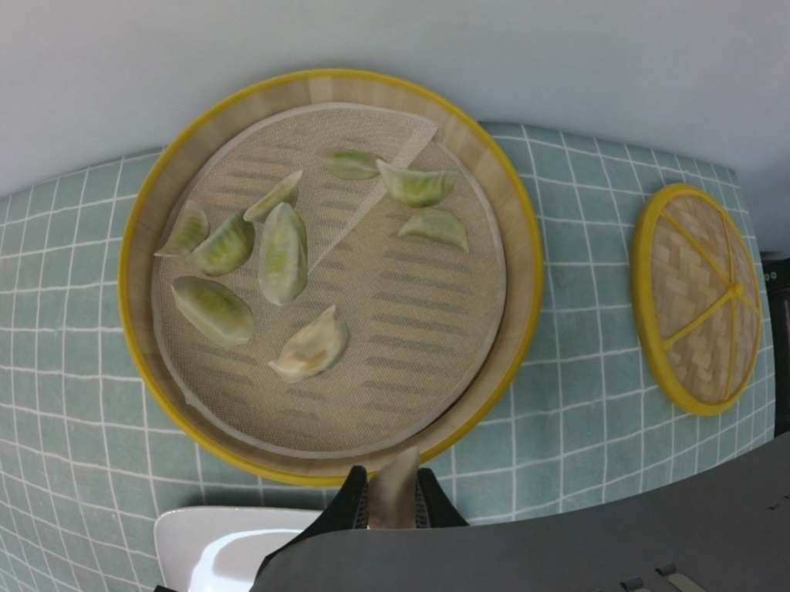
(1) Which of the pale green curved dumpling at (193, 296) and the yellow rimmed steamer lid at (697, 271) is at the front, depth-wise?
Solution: Looks like the pale green curved dumpling.
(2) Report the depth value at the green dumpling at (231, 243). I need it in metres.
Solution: Looks like 0.202 metres.
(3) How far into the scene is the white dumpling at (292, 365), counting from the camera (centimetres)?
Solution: The depth is 19.3 centimetres.
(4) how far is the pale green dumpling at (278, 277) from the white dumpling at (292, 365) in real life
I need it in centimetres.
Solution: I get 5.2 centimetres.
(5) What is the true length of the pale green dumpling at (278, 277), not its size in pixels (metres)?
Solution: 0.060 metres, roughly.
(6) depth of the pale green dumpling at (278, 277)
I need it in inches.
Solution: 7.9 inches or so.
